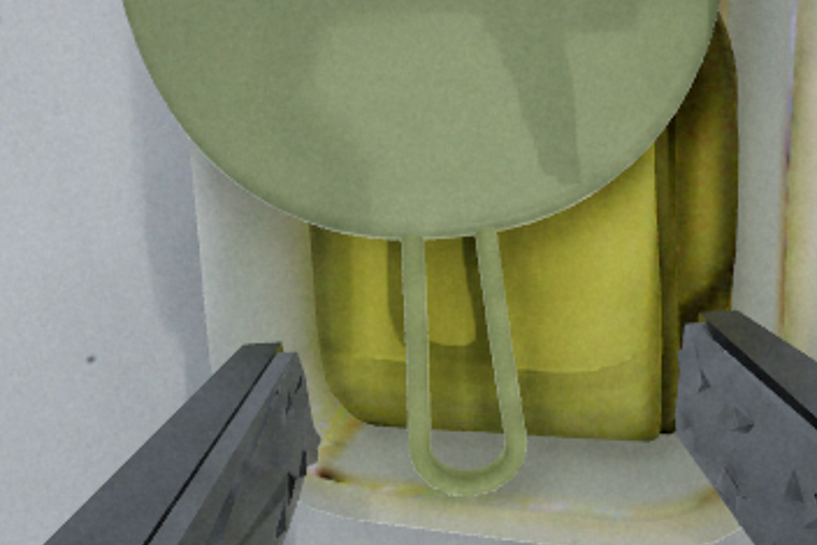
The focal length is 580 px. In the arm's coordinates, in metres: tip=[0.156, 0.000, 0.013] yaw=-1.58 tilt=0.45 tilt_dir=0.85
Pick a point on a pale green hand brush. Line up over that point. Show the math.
Pale green hand brush: at (521, 33)
Going straight down, the gripper lands at: (578, 330)
Offset right in the picture ≈ -0.006 m
Offset up in the picture ≈ 0.057 m
Picture right, in the arm's axes = (cos(yaw), sin(yaw)) = (cos(-1.58), sin(-1.58)) = (-0.009, -1.000)
Picture up, in the arm's axes = (-sin(yaw), cos(yaw)) = (1.000, -0.009)
Move = offset right · picture right + offset up · picture up = -0.006 · (-0.009, -1.000) + 0.057 · (1.000, -0.009) = (0.057, 0.005) m
Goal = tip + move = (0.156, 0.000) + (0.057, 0.005) = (0.213, 0.005) m
Length of the move = √(0.057² + 0.005²) = 0.057 m
Lined up already (within 0.02 m)? 0.057 ≥ 0.02, so no
